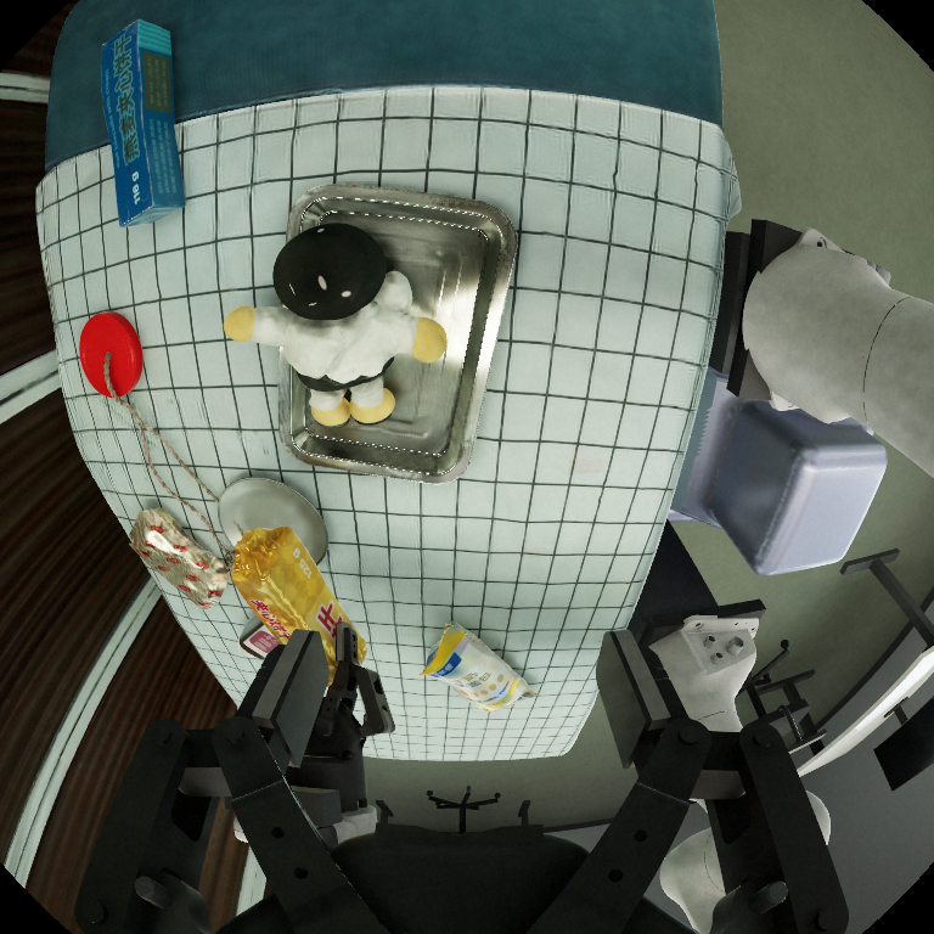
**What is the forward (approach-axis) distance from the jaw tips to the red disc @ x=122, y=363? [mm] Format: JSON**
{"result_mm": 235}

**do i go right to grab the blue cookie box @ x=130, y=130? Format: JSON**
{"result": false}

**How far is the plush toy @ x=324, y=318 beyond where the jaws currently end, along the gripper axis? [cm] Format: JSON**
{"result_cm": 18.5}

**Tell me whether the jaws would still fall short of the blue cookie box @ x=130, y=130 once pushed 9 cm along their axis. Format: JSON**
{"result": true}

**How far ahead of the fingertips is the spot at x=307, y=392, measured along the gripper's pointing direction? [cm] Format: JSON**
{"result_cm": 26.1}

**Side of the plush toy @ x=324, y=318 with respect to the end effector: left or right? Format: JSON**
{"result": "left"}

